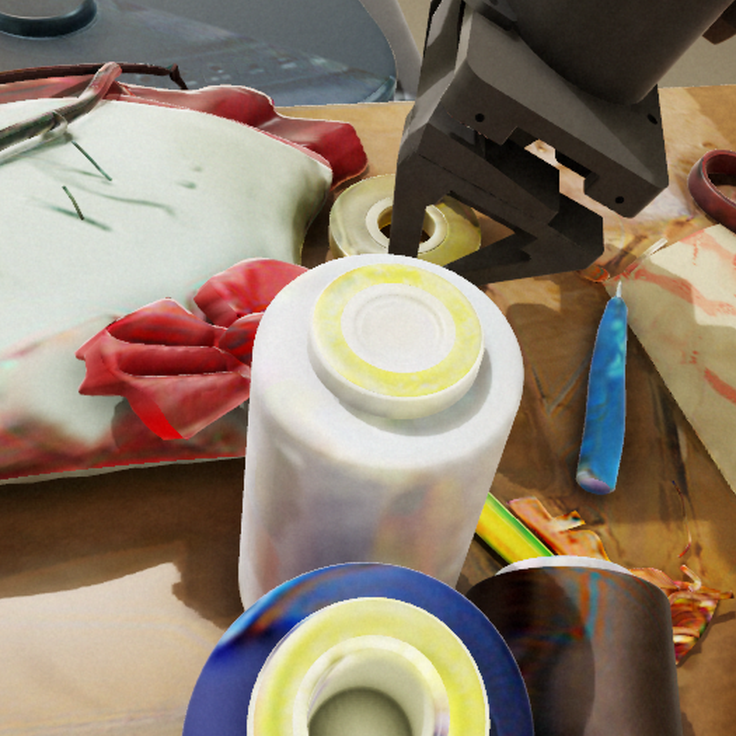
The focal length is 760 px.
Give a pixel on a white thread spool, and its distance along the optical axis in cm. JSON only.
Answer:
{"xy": [332, 463], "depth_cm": 11.9}

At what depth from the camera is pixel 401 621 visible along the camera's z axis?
0.098m

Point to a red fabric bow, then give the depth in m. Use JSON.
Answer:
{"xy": [178, 386], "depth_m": 0.180}

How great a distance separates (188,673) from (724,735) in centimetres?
14.7

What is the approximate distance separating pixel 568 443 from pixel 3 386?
0.168 m

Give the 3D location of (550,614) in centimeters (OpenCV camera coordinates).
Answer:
(4.1, 5.6, 16.6)

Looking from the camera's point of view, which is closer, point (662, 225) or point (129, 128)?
point (129, 128)

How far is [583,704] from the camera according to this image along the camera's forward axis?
153 millimetres

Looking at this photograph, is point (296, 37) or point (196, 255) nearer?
point (196, 255)

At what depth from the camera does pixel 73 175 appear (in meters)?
0.234

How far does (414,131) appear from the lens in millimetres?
200

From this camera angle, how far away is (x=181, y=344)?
0.199 meters

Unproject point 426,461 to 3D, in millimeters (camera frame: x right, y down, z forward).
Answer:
(10, 15, 118)

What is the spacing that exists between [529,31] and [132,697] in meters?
0.199

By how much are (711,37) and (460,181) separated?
0.083m

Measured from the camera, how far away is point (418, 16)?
5.856ft

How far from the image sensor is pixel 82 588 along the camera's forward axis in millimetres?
213

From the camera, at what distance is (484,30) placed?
0.193 metres

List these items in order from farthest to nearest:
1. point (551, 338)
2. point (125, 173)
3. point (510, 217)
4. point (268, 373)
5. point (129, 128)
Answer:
point (551, 338) → point (129, 128) → point (125, 173) → point (510, 217) → point (268, 373)
